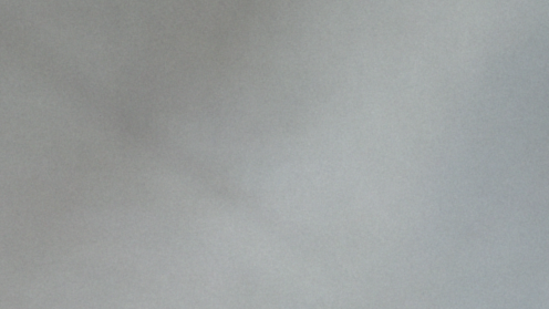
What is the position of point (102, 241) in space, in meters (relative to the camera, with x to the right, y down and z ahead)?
(-0.046, 0.023, 0.348)

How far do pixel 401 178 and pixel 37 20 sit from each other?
0.10 meters

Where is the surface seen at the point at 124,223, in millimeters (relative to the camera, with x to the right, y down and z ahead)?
(-39, 18, 345)

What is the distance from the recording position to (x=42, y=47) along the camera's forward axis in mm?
315

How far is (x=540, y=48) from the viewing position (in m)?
0.32

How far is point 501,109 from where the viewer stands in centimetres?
33.2

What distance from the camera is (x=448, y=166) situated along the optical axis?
13.43 inches

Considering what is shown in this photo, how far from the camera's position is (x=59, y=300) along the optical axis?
35.9cm

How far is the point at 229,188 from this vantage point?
341mm

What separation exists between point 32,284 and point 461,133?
0.397ft

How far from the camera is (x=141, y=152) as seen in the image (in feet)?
1.09

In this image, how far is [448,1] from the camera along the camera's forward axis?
12.40 inches

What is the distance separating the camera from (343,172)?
34.0cm

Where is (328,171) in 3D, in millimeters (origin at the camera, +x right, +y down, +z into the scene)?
(14, 4, 340)
